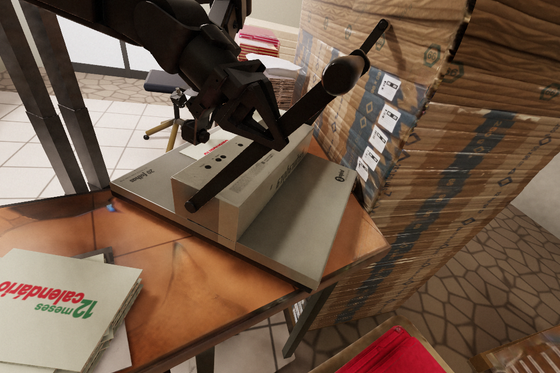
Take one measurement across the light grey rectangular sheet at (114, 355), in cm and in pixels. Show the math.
Physical size ≈ 4.5 cm
Opposite edges: (105, 350), (132, 366)
Size in the image = √((132 - 105)² + (366 - 350)²) = 31 px
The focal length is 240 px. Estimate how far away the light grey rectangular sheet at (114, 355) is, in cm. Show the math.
Depth = focal length × physical size / size in the image = 240 × 4.5 / 31 = 34.8 cm
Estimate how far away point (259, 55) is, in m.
1.127
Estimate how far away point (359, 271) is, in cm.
97.1
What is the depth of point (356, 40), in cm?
72.8
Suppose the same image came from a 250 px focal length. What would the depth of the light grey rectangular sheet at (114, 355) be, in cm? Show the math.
Depth = focal length × physical size / size in the image = 250 × 4.5 / 31 = 36.3 cm
